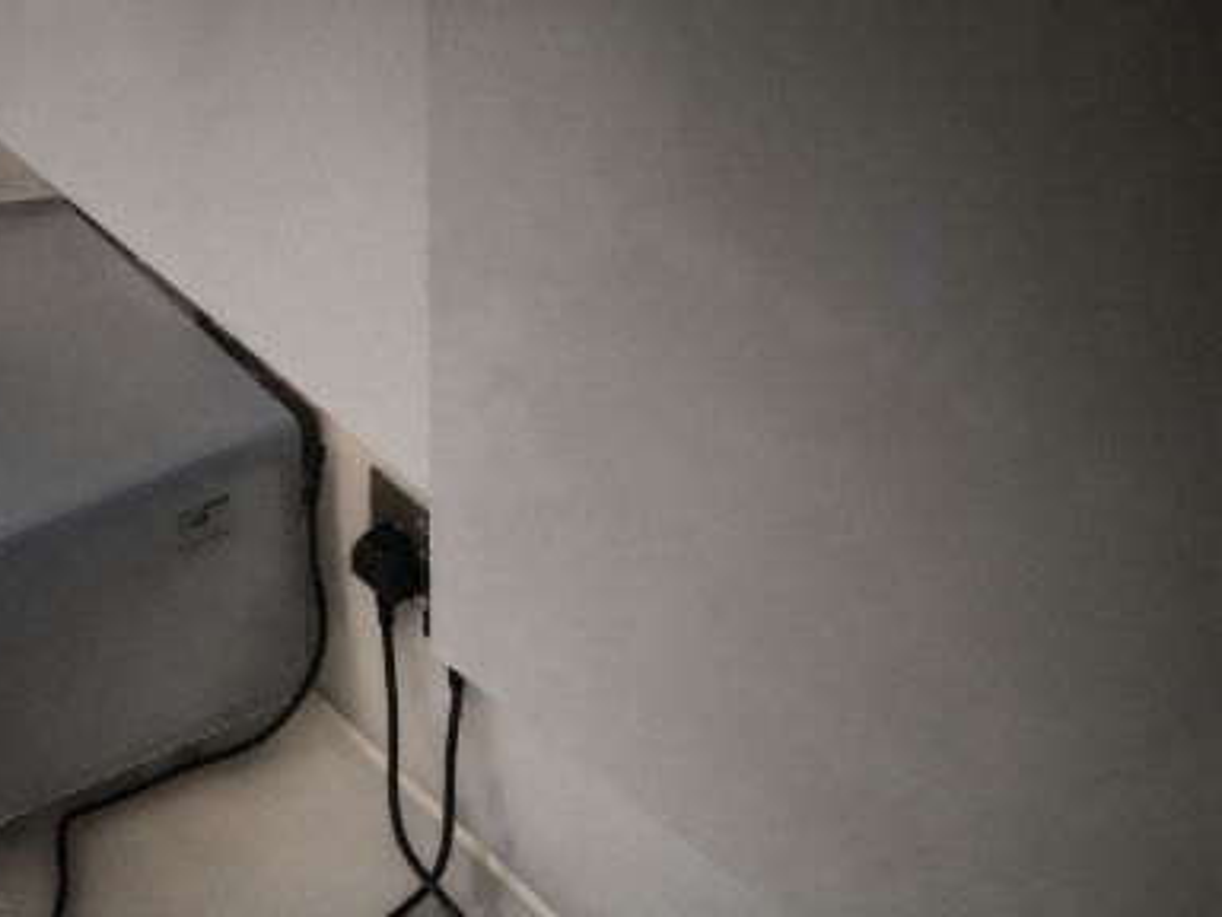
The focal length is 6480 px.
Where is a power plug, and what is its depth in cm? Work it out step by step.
Pixel: (383, 565)
Endpoints: (369, 528), (404, 601)
Apparent size = sqrt((404 - 369)^2 + (601 - 528)^2) = 81 px
Real size: about 5.2 cm
Depth = focal length * real size / apparent size = 6480 * 5.2 / 81 = 416.0 cm
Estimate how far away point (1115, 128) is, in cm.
281.2
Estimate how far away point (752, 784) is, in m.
3.253
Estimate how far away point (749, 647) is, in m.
3.204
